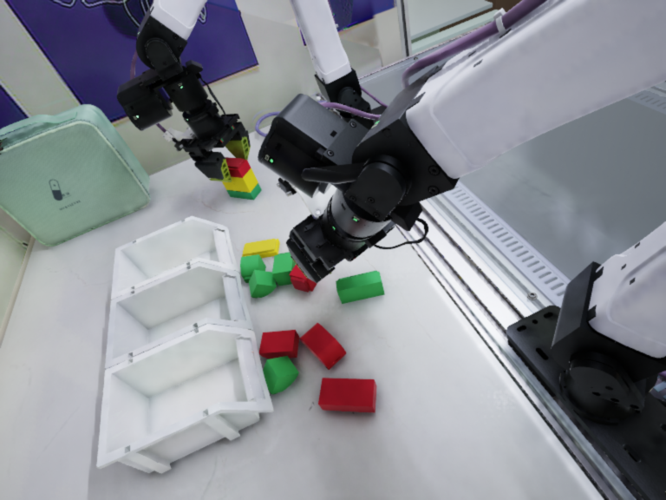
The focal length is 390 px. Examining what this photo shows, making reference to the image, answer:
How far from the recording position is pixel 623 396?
1.005 ft

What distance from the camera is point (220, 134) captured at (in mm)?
694

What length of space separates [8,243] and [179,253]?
45.7 cm

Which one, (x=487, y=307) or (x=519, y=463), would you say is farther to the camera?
(x=487, y=307)

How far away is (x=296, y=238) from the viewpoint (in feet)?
1.405

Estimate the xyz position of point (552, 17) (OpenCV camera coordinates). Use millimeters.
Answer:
(95, -101, 168)

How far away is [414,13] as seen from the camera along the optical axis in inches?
50.21

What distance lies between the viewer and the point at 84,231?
0.864 meters

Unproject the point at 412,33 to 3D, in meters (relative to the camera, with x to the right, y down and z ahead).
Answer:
(0.240, -0.654, 1.169)

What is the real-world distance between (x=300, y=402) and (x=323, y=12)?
59.1 cm

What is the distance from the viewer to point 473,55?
209mm

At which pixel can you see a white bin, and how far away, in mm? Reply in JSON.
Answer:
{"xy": [166, 415], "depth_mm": 513}

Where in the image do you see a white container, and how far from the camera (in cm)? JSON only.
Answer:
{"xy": [162, 318], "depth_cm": 61.6}

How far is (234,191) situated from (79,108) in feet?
1.133

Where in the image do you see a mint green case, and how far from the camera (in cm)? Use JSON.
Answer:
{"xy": [94, 167], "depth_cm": 78.3}

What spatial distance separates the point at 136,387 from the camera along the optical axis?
0.513 metres

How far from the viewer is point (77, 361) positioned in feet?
2.027

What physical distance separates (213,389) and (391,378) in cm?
23.9

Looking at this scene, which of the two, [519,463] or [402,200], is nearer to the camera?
[402,200]

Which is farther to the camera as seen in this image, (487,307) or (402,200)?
(487,307)
